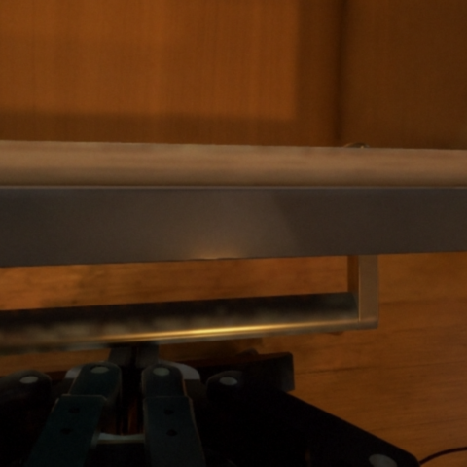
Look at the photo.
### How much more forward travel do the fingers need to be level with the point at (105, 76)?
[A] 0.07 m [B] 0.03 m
A

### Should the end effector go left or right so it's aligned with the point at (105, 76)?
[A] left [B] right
A

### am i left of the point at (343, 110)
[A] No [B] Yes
B

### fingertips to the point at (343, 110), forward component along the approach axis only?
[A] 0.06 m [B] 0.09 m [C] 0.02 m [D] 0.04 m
B

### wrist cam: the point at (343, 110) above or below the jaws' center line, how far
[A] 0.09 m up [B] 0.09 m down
A

